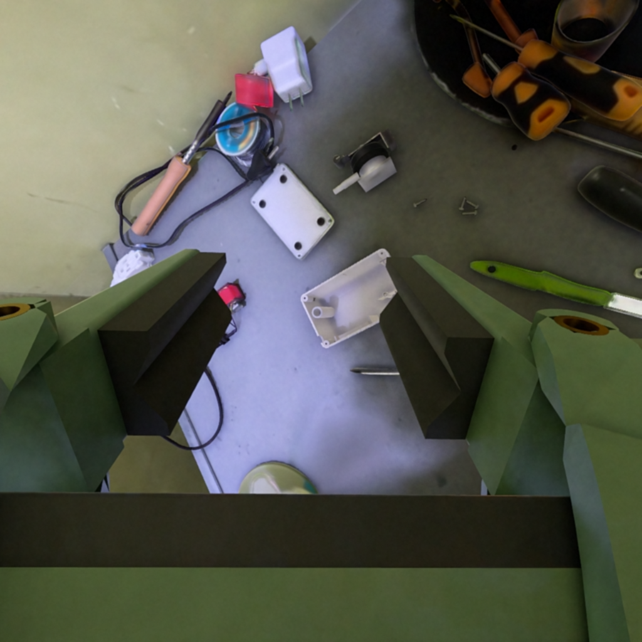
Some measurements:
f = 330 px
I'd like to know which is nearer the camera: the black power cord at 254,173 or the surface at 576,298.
The surface at 576,298
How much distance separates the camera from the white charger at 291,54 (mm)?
Approximately 321 mm
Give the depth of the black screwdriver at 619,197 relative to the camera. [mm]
Approximately 240 mm
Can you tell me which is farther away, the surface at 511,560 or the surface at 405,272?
The surface at 405,272
